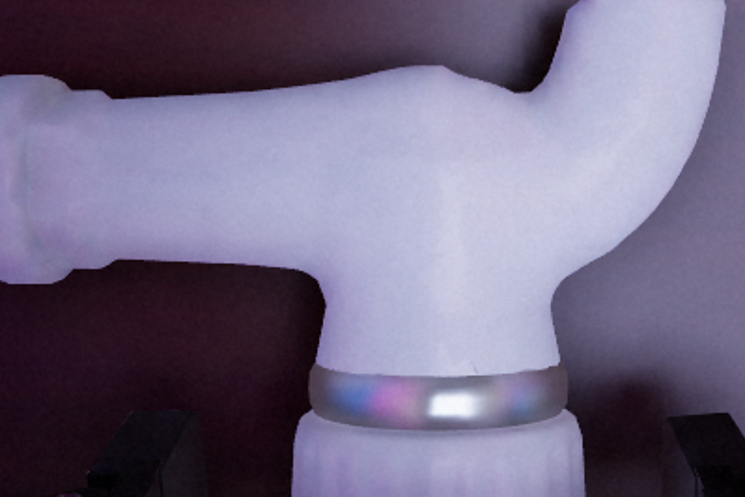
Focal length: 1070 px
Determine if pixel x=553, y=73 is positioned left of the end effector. No
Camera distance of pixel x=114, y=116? Approximately 136 mm
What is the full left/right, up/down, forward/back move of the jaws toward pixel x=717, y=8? Right 36 mm, up 59 mm and forward 8 mm
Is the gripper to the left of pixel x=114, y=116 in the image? No
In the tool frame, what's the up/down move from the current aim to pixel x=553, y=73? Up 51 mm
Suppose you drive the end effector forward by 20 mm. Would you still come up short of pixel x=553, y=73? No
